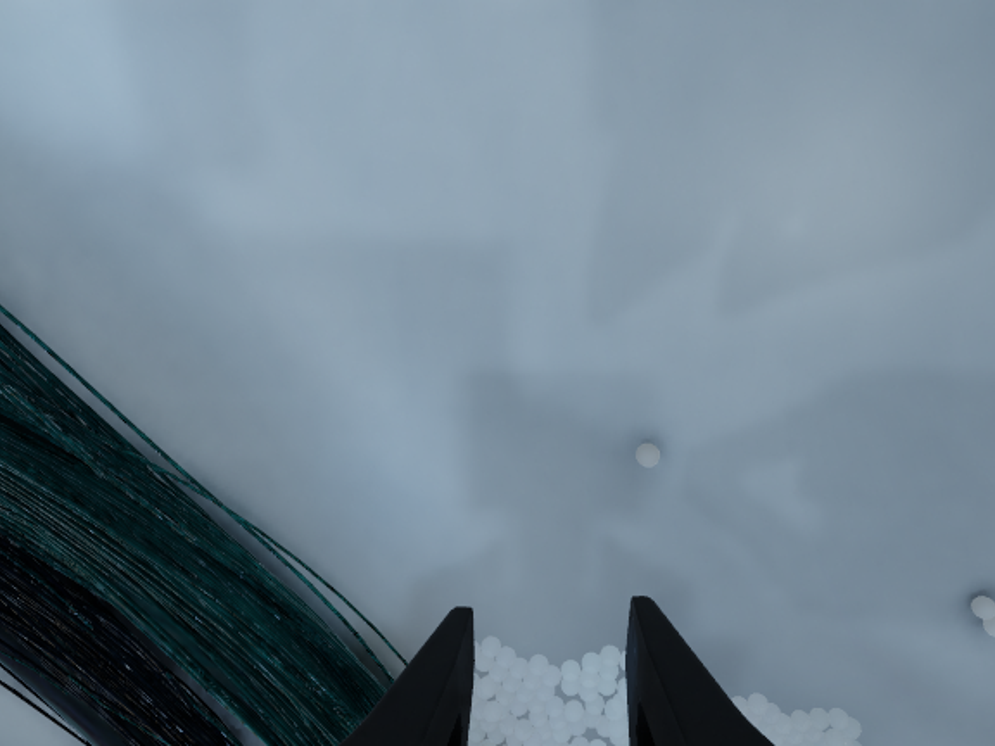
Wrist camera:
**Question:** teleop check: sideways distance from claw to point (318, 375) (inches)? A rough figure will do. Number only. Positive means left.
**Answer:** +2

